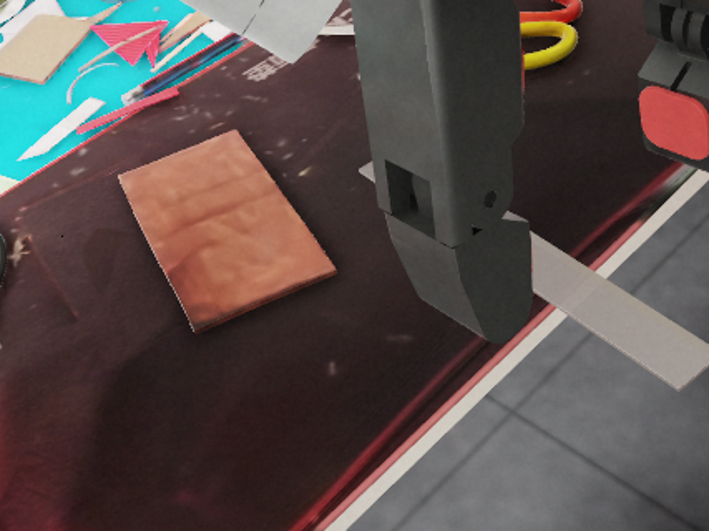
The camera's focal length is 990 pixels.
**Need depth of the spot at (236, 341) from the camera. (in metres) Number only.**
0.452

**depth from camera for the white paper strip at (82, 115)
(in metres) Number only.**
0.612

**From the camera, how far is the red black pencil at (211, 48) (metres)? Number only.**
0.643

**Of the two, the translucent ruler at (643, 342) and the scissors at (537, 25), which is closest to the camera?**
translucent ruler

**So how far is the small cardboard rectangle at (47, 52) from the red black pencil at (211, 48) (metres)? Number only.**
0.116

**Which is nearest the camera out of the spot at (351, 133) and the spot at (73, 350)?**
spot at (73, 350)

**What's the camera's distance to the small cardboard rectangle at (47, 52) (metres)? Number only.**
0.667

